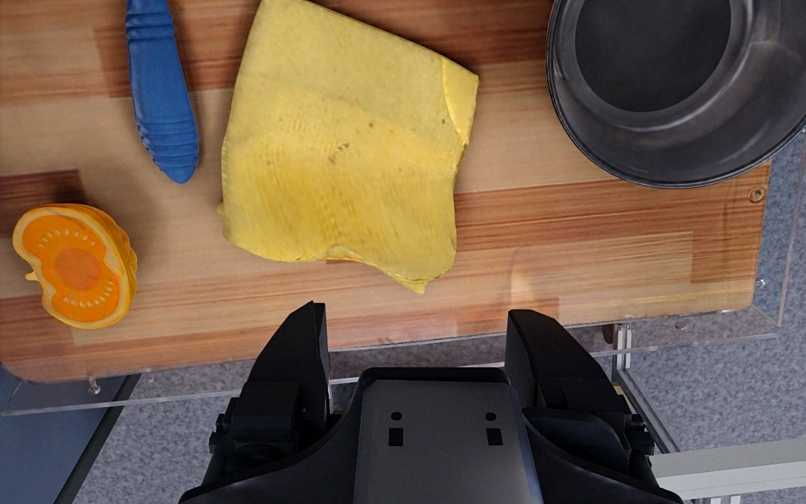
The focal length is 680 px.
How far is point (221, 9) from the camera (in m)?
0.294
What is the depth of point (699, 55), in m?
0.312
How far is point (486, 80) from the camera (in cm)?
31.2
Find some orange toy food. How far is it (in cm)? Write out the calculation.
Pixel: (77, 252)
Opposite edges: (56, 203), (103, 326)
Apparent size = sqrt((103 - 56)**2 + (326 - 203)**2) = 132 px
Actual size ~ 6.1 cm
Distance = focal length * actual size / apparent size = 680 * 6.1 / 132 = 31.4 cm
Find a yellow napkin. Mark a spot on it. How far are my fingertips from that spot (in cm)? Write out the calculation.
Where the fingertips would meet: at (417, 344), depth ~ 19.9 cm
Yellow napkin: at (363, 166), depth ~ 31.5 cm
Forward = object depth - fingertip depth = 31.5 - 19.9 = 11.6 cm
Right of the fingertips ~ -2.2 cm
Down from the fingertips ~ -6.6 cm
Straight-line distance = sqrt(forward**2 + right**2 + down**2) = sqrt(11.6**2 + (-2.2)**2 + (-6.6)**2) = 13.5 cm
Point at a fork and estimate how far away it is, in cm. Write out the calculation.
Pixel: (155, 77)
Opposite edges: (132, 97), (185, 85)
Apparent size = sqrt((185 - 132)**2 + (97 - 85)**2) = 54 px
Actual size ~ 2.3 cm
Distance = focal length * actual size / apparent size = 680 * 2.3 / 54 = 29.0 cm
